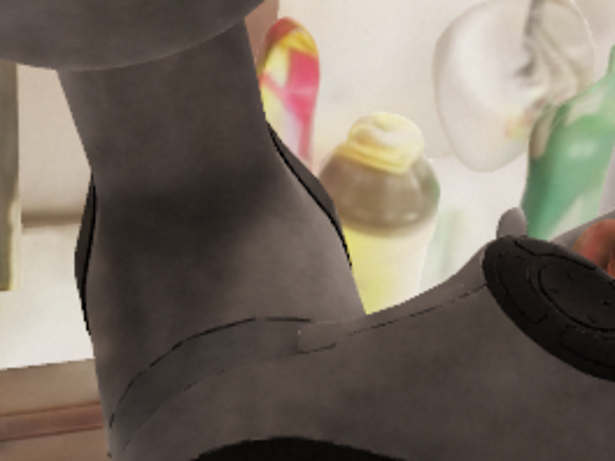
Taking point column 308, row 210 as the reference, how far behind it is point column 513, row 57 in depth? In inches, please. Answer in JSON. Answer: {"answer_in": 62.0}
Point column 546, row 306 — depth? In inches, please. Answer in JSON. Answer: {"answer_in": 20.5}
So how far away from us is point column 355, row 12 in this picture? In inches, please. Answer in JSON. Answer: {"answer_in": 89.6}
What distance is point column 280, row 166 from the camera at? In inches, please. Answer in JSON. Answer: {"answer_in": 23.0}
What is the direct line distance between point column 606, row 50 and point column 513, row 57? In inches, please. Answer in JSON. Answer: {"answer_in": 12.4}
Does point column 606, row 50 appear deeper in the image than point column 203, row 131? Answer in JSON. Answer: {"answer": true}
